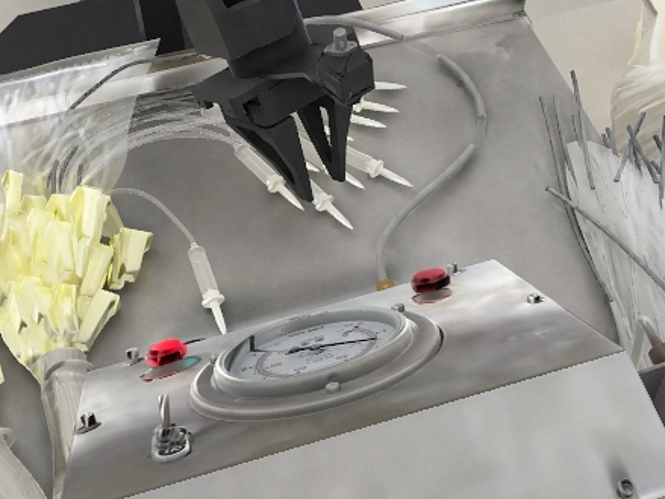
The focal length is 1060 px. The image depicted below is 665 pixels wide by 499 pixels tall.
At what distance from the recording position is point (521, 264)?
29.73 inches

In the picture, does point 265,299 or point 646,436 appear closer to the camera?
point 646,436

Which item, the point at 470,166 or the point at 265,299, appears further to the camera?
the point at 470,166

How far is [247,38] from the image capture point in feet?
2.169

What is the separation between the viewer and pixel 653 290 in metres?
0.718

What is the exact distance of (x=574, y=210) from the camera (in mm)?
776

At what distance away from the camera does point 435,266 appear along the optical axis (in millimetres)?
755

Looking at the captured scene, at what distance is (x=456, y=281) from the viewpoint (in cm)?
63.3

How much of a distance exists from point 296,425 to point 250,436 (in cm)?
2.1

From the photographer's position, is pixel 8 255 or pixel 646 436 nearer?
pixel 646 436

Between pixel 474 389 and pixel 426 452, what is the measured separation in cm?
3.9

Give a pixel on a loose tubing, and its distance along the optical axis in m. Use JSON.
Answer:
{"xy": [646, 202], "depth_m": 0.766}

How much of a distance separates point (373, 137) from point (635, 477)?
443mm

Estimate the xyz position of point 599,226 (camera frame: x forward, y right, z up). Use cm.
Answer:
(75.4, 19.0, 1.6)

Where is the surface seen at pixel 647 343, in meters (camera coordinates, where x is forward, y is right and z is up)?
(0.697, 0.208, -0.062)

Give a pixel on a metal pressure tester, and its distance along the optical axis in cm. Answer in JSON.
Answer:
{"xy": [485, 475], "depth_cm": 44.2}

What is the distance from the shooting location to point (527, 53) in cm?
88.4

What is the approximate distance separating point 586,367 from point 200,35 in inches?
13.66

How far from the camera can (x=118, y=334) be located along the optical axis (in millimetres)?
725
